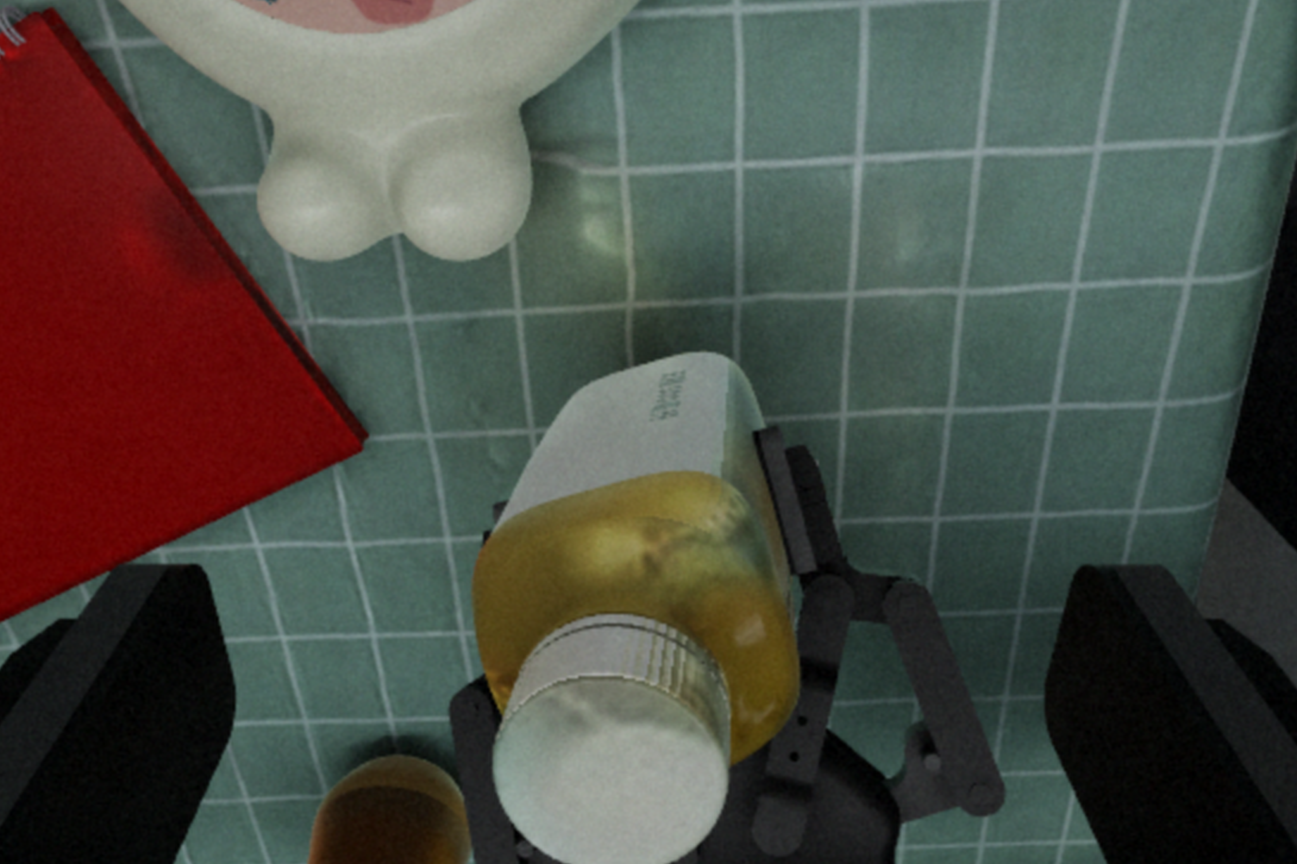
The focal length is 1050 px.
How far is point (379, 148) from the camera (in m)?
0.300
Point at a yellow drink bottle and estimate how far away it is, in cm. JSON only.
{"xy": [650, 517], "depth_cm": 20.6}
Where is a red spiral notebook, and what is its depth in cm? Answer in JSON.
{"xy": [77, 410], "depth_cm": 37.7}
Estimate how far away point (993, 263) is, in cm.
36.2
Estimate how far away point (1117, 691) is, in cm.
9.4
